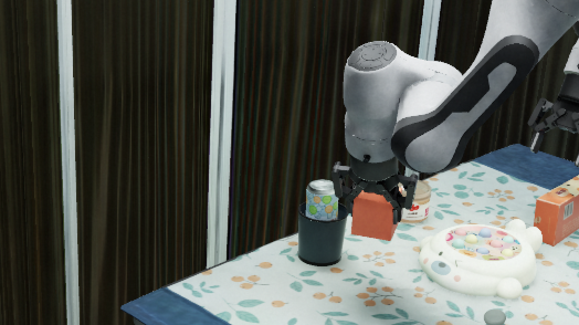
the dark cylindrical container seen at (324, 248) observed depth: 1.71m.
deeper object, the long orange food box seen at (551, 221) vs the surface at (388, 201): The long orange food box seen at (551, 221).
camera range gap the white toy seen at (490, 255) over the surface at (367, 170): 0.23m.
